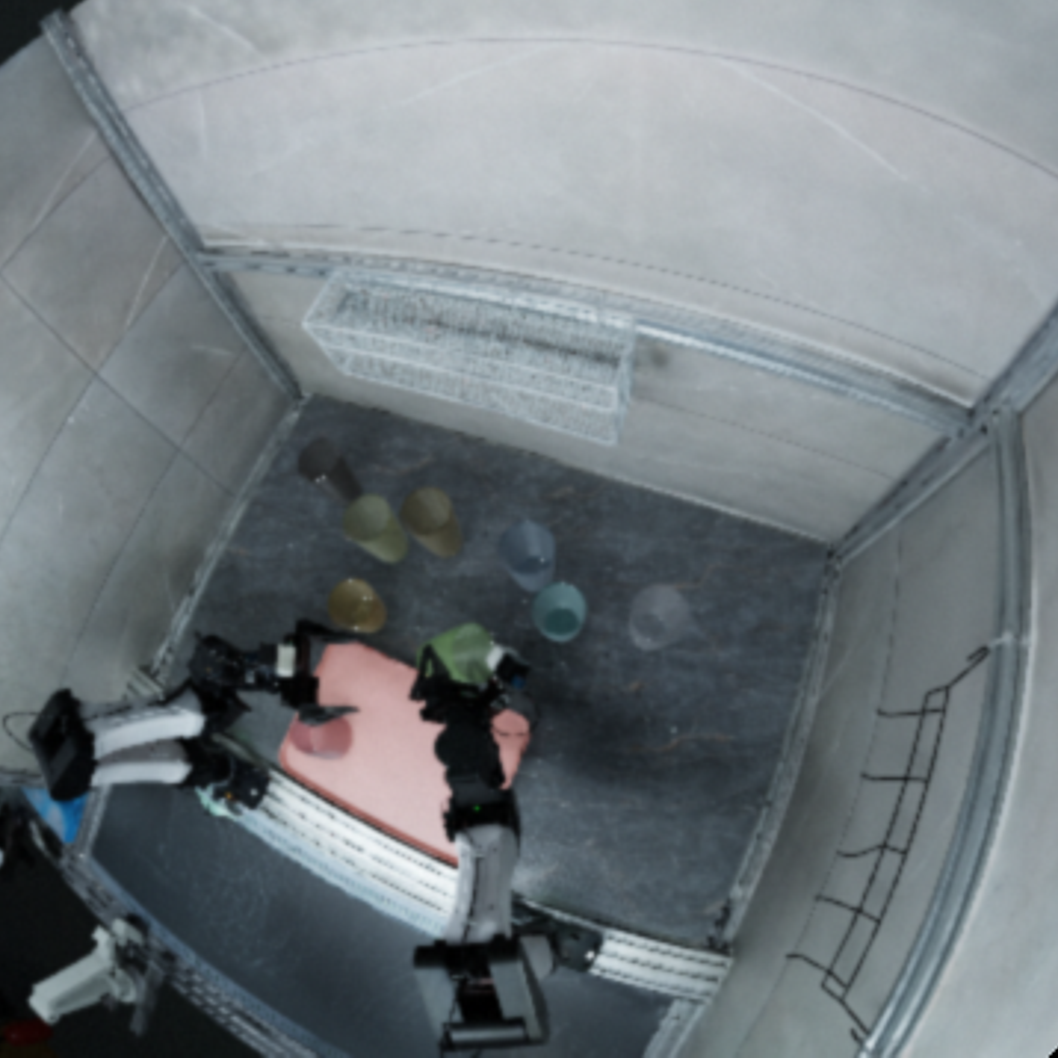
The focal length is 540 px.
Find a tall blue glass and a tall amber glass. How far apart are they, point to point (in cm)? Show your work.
Tall blue glass: pixel (536, 542), depth ~ 86.2 cm
Tall amber glass: pixel (435, 503), depth ~ 89.7 cm
Gap across the image ~ 17.6 cm
Depth gap = 89.7 - 86.2 = 3.5 cm
Distance = sqrt(gap across the image**2 + depth gap**2) = sqrt(17.6**2 + 3.5**2) = 17.9 cm
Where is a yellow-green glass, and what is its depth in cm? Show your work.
Location: (362, 527)
Opposite edges: (351, 502), (404, 555)
Size in the image = sqrt((404 - 351)**2 + (555 - 502)**2) = 75 px
Actual size ~ 13.1 cm
Depth = focal length * actual size / size in the image = 540 * 13.1 / 75 = 94.3 cm
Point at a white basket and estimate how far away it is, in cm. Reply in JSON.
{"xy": [353, 291], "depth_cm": 73.3}
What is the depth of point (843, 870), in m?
0.456
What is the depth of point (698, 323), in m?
0.568
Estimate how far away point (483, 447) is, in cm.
103.1
